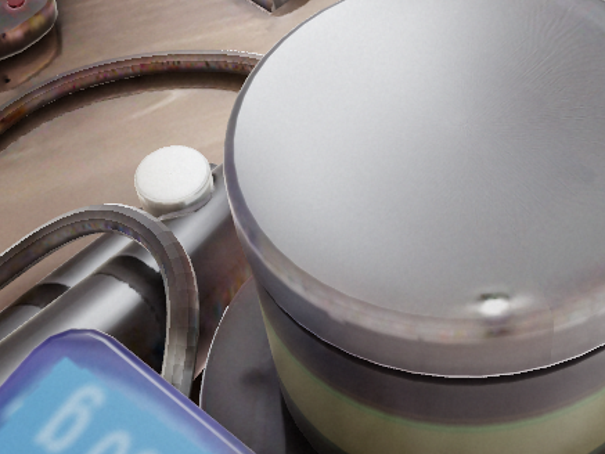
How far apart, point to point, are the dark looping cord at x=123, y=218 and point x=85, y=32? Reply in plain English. Straight-line distance, the dark looping cord at x=123, y=218 to point x=85, y=32: 141 mm.
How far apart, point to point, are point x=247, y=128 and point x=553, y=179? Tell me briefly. Straight-line distance, point x=247, y=128 to point x=553, y=179: 55 mm.
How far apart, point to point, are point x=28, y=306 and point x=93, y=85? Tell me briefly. Straight-line distance, point x=28, y=306 to point x=93, y=85: 106 mm.
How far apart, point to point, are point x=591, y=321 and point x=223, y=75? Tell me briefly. Straight-line distance, point x=591, y=321 to point x=223, y=75: 223 mm.
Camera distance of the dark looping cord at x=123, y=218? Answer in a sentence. The dark looping cord at x=123, y=218 has a depth from the camera of 287 mm.
